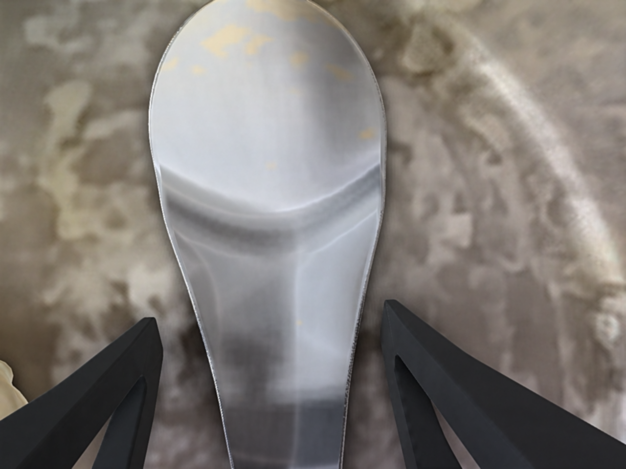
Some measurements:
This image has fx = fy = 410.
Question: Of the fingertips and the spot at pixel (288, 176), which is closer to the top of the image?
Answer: The spot at pixel (288, 176)

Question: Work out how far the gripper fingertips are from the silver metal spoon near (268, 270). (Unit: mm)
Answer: Roughly 15 millimeters

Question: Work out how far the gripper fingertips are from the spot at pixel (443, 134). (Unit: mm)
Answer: Roughly 77 millimeters

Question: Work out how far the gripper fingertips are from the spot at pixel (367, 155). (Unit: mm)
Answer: Roughly 53 millimeters

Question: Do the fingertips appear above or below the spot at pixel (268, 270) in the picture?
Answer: Below

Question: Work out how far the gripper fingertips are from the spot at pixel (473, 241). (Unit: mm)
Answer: Roughly 65 millimeters

